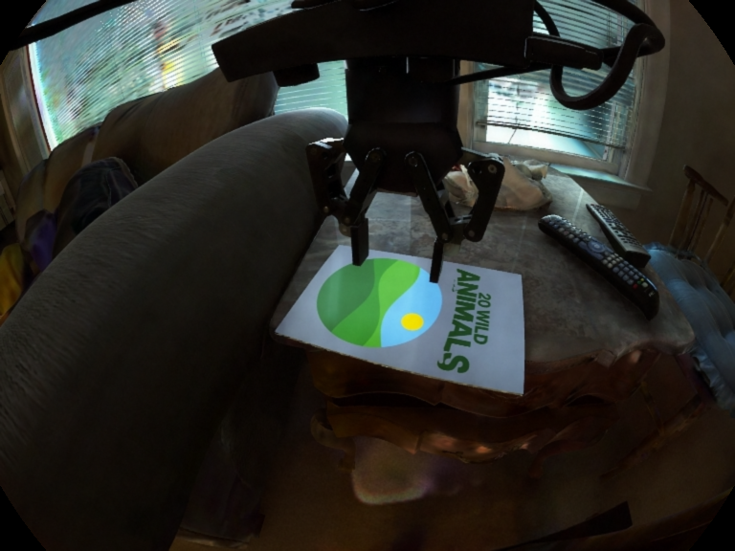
Query: Depth of the point at (525, 296) from the viewer?
A. 19 cm B. 28 cm
Result: B
Query: At what distance from the camera does the grey remote control at (619, 235) appear?
A. 32 cm B. 70 cm
Result: A
Query: Estimate the distance between the camera and the magazine at (475, 322).
A. 14 cm B. 7 cm C. 49 cm D. 26 cm
Result: D
Query: How far is the black remote control at (607, 260) from me, looking through this camera?
A. 13 cm B. 58 cm C. 27 cm
Result: C
Query: What's the distance to the point at (104, 406) from the camera position?
A. 40 cm B. 11 cm C. 21 cm D. 78 cm
Result: B
Query: depth of the big window blind at (270, 11)
A. 59 cm B. 30 cm
Result: A
